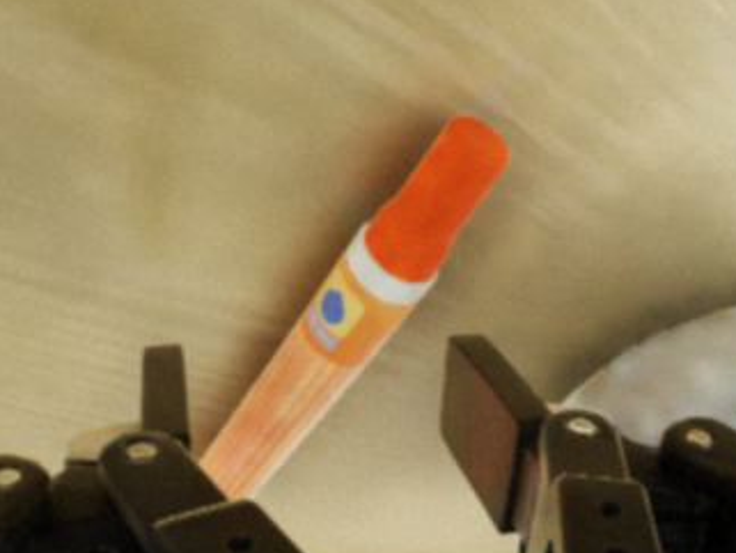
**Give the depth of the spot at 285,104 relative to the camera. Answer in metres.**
about 0.140 metres

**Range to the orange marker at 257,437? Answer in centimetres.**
about 18.9 centimetres

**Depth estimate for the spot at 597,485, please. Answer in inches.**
about 4.3 inches

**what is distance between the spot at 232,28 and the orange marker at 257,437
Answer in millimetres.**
about 94 millimetres

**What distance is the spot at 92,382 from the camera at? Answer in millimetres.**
about 188 millimetres

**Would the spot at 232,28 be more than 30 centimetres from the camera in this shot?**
no

